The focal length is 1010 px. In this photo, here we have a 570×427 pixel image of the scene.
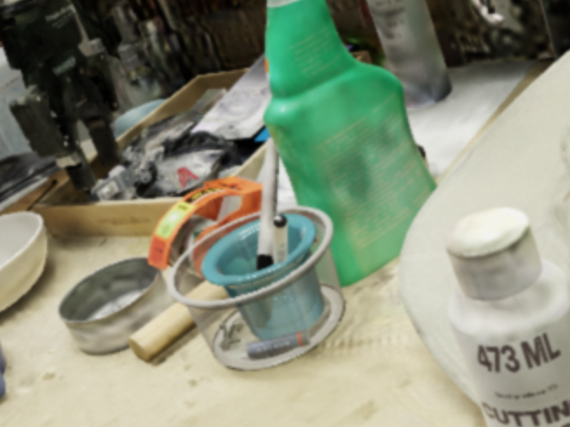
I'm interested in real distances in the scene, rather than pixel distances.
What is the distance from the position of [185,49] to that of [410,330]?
654 millimetres

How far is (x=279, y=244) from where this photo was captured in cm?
61.7

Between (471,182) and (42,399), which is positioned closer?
(471,182)

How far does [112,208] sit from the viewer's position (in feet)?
3.021

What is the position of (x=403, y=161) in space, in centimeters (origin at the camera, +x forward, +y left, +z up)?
(72.6, -8.5, 3.8)

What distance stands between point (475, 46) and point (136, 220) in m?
0.372

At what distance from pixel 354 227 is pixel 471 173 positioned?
0.091 m

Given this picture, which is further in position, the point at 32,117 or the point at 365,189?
the point at 32,117

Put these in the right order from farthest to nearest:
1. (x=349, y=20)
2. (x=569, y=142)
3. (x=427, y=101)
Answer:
(x=349, y=20)
(x=427, y=101)
(x=569, y=142)

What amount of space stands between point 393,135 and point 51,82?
33.6 centimetres

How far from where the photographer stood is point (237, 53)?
1166 mm

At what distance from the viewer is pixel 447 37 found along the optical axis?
100.3 cm

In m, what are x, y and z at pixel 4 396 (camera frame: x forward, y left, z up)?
(0.765, 0.214, -0.139)

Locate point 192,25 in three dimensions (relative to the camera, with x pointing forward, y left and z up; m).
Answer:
(1.180, 0.108, 0.221)

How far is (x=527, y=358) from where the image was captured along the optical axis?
0.378 m

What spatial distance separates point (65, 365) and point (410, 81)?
40.9 cm

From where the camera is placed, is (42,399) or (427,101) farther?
(427,101)

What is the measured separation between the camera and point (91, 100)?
937 millimetres

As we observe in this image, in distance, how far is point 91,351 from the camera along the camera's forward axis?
76.5 centimetres

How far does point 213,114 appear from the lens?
3.262 feet

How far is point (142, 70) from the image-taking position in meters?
1.169

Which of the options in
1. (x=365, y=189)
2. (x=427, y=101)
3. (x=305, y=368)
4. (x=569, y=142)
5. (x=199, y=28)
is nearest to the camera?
(x=569, y=142)

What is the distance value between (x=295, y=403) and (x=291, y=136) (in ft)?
0.583
